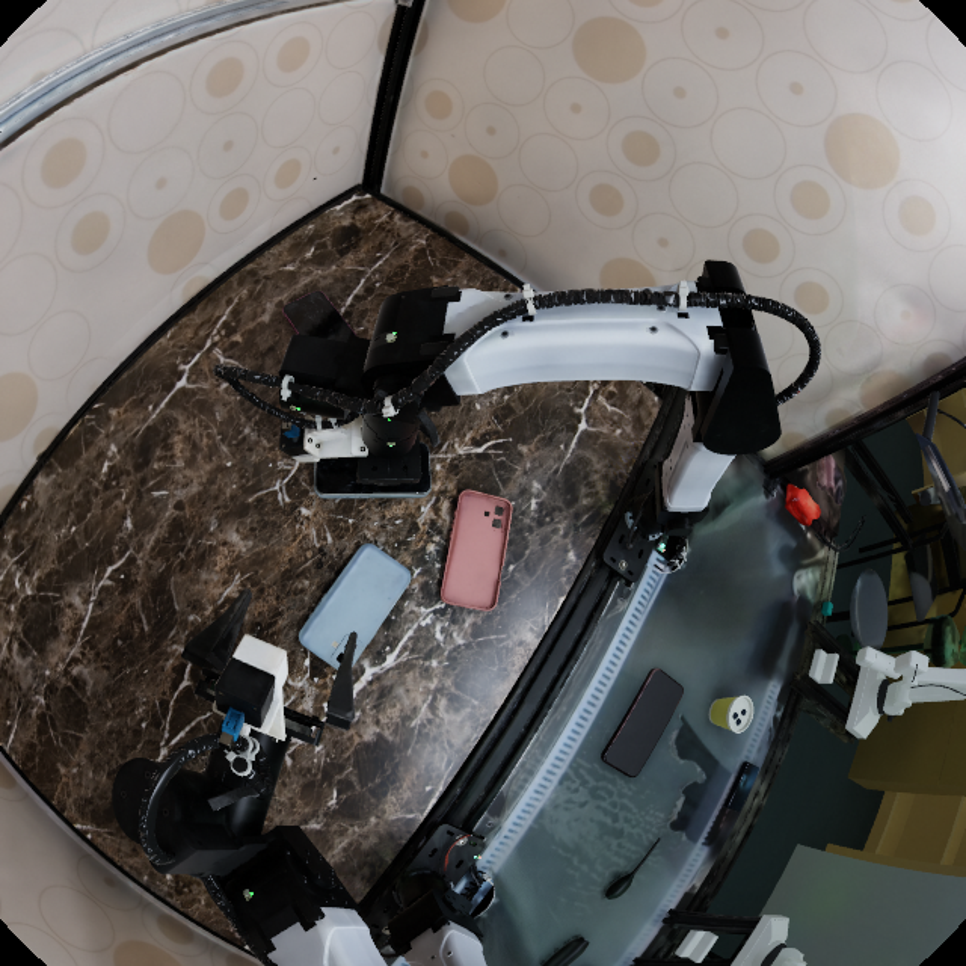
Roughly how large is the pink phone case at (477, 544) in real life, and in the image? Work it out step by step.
Real size ≈ 15.2 cm
Endpoints: (466, 608), (487, 494)
Apparent size = sqrt((487 - 466)^2 + (608 - 494)^2) = 116 px
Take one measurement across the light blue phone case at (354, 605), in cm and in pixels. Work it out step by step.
Real size ≈ 7.3 cm
Endpoints: (329, 588), (380, 624)
Apparent size = sqrt((380 - 329)^2 + (624 - 588)^2) = 62 px
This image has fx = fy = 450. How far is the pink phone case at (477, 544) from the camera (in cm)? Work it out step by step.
Depth = focal length * real size / apparent size = 450 * 15.2 / 116 = 59.0 cm
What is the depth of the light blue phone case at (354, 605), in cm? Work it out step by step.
Depth = focal length * real size / apparent size = 450 * 7.3 / 62 = 53.0 cm
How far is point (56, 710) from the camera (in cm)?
33.5
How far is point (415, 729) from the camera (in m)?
0.483
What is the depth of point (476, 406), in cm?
64.0
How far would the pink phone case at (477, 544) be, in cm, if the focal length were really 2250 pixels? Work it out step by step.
Depth = focal length * real size / apparent size = 2250 * 15.2 / 116 = 294.8 cm
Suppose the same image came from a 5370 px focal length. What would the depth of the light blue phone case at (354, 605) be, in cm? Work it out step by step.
Depth = focal length * real size / apparent size = 5370 * 7.3 / 62 = 632.3 cm
